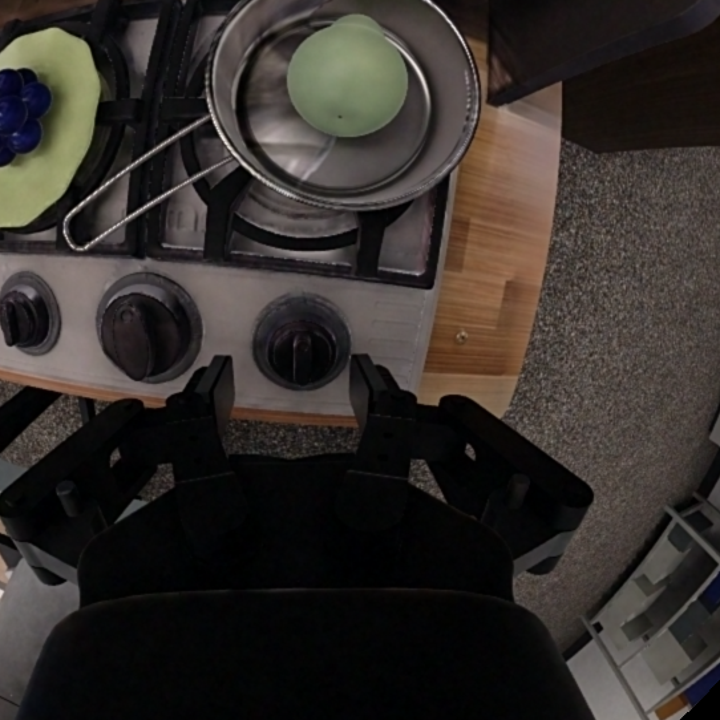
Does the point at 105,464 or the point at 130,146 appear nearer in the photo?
the point at 105,464

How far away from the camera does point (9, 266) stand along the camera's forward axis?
5.19 inches

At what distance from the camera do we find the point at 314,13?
10.2 centimetres

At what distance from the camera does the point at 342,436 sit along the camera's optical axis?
0.85m

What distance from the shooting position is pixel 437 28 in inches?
3.74

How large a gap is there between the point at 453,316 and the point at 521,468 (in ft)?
0.43

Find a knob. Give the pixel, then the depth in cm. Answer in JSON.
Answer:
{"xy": [290, 339], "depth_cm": 16.3}

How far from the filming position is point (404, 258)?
0.567ft

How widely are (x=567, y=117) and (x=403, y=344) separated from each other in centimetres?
71.2

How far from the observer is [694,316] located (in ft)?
3.22

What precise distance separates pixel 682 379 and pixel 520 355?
146.5cm

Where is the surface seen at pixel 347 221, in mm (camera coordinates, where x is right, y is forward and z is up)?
(-5, 161, 64)

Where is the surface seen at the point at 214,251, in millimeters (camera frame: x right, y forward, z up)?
(-59, 138, 44)

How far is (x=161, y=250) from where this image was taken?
0.14m

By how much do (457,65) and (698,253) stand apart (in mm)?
1429

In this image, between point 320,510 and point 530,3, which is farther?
point 530,3

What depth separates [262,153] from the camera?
12.5cm

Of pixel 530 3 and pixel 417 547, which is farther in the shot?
pixel 530 3

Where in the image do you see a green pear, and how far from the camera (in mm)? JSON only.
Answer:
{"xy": [339, 101], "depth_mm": 92}
